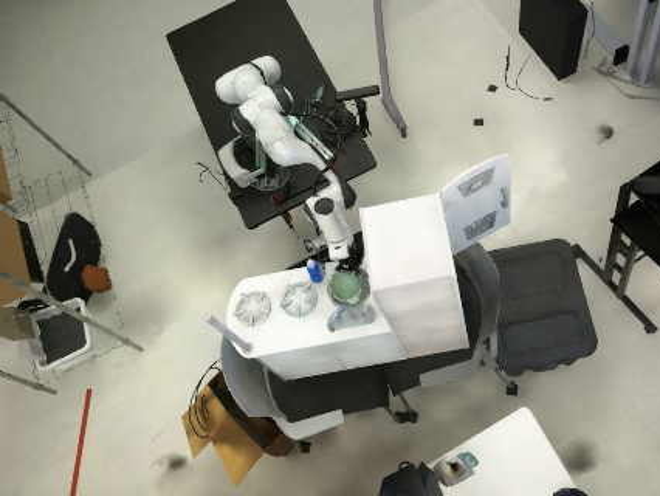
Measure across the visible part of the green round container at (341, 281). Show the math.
Actual span ≈ 11.3 cm
Edge pixels: (330, 283), (360, 291)
Apparent span = √((360 - 330)² + (291 - 283)²) = 31 px
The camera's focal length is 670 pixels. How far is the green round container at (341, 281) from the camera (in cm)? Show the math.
Depth = focal length × actual span / apparent span = 670 × 11.3 / 31 = 244.2 cm
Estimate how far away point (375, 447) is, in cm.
304.6
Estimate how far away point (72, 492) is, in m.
3.194
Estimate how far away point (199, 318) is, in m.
3.459
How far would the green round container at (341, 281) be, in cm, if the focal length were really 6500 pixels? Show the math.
Depth = focal length × actual span / apparent span = 6500 × 11.3 / 31 = 2369.4 cm
